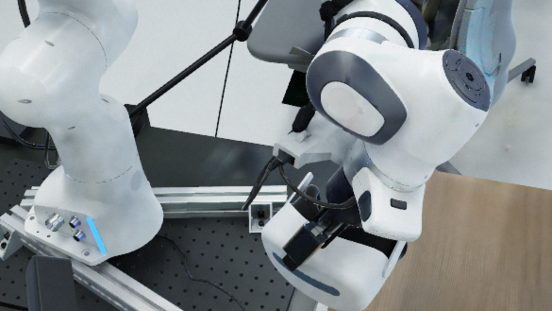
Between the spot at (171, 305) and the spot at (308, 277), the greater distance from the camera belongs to the spot at (171, 305).
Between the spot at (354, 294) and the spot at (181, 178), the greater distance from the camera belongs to the spot at (181, 178).
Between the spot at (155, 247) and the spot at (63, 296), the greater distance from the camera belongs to the spot at (155, 247).
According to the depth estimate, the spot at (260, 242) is 120.1 cm from the camera.
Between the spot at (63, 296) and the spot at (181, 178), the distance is 69.3 cm.
